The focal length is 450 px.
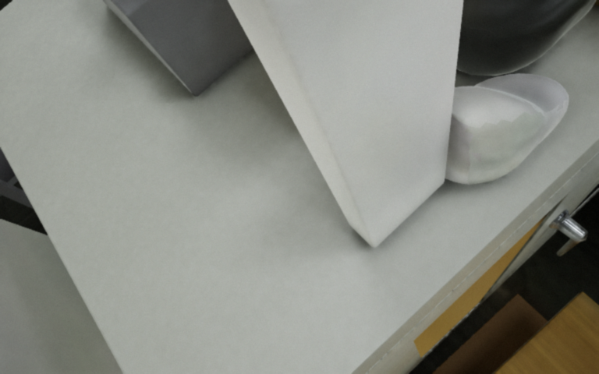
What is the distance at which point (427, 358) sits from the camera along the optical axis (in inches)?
47.08

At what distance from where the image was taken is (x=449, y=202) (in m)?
0.254

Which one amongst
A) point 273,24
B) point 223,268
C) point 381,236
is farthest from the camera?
point 223,268

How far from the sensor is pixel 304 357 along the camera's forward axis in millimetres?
243

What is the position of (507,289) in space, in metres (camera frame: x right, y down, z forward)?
(0.558, 0.275, 1.206)

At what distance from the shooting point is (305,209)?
0.901ft

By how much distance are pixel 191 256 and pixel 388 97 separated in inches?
7.40

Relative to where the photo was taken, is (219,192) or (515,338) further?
(515,338)

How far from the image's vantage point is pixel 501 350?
1.143 meters

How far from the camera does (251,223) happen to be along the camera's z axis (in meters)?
0.281

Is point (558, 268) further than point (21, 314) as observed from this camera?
Yes

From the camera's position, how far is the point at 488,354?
114.8 centimetres

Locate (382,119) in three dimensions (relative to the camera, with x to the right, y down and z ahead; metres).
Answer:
(0.027, -0.022, 0.145)

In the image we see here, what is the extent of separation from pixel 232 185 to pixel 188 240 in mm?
45

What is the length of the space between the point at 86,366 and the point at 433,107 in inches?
16.19

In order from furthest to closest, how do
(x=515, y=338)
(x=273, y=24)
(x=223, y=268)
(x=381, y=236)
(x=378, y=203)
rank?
(x=515, y=338) → (x=223, y=268) → (x=381, y=236) → (x=378, y=203) → (x=273, y=24)

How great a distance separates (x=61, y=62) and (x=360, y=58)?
35.3 centimetres

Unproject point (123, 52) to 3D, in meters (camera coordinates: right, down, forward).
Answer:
(-0.143, -0.110, 0.366)

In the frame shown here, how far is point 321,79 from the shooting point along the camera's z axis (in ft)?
0.353

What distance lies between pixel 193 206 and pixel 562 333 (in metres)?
0.819

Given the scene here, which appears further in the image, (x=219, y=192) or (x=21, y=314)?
(x=21, y=314)

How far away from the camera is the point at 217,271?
274mm

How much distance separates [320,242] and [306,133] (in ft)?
0.423
